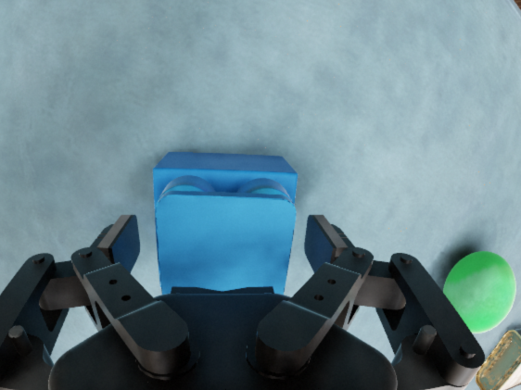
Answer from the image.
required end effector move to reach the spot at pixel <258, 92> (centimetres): right 1.9, up 6.8 and forward 2.2
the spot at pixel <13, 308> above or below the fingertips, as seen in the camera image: below
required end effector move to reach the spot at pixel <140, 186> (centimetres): left 4.7, up 1.5 and forward 2.2
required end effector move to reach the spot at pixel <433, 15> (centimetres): right 13.0, up 13.0 and forward 2.1
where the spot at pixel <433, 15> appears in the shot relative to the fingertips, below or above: above
